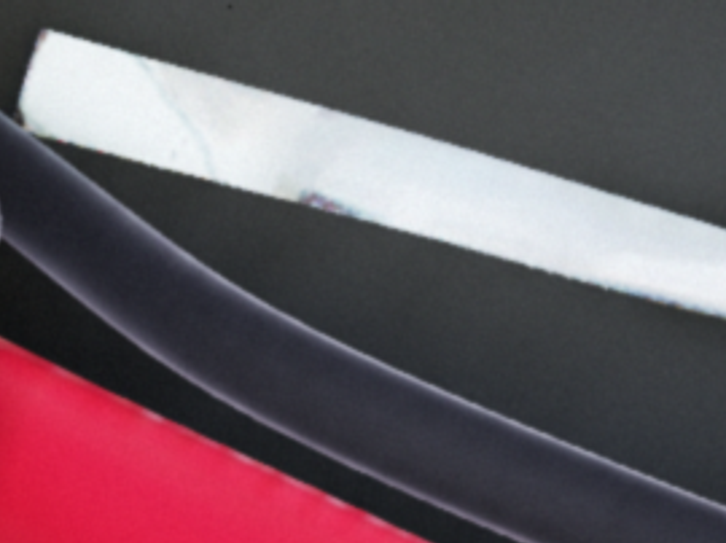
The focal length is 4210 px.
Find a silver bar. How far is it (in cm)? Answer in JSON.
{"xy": [461, 213], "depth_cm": 54.0}
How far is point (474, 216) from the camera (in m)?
0.539
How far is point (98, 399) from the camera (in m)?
0.511
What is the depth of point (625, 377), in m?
0.532
